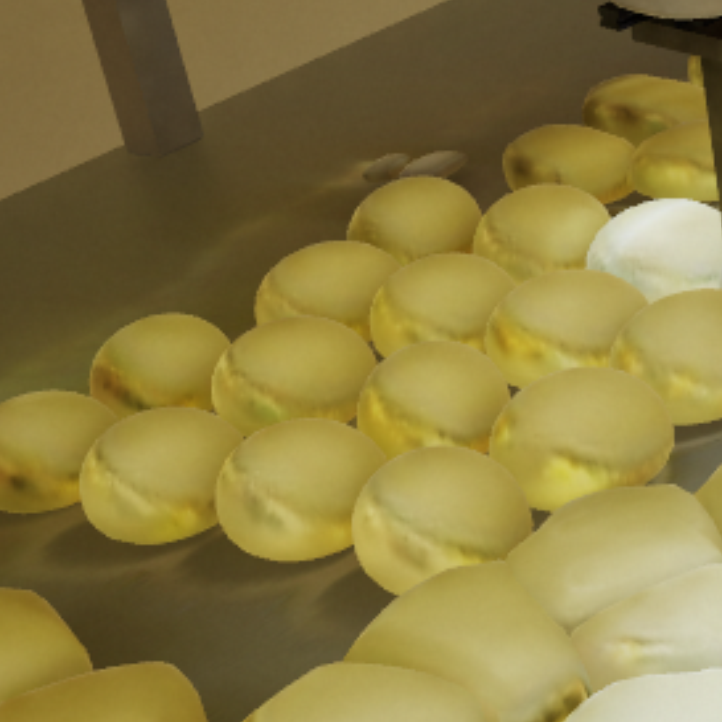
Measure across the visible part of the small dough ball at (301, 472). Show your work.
True size: about 4.2 cm
Edges: (266, 557), (324, 417)
Apparent size = sqrt((324 - 266)^2 + (557 - 417)^2) = 152 px
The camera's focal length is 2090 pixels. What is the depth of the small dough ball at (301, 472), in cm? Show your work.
Depth = focal length * true size / apparent size = 2090 * 4.2 / 152 = 57.8 cm
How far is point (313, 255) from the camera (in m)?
0.702
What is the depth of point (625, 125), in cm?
83.0
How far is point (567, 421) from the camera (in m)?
0.556
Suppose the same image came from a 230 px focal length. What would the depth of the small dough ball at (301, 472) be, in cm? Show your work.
Depth = focal length * true size / apparent size = 230 * 4.2 / 152 = 6.4 cm
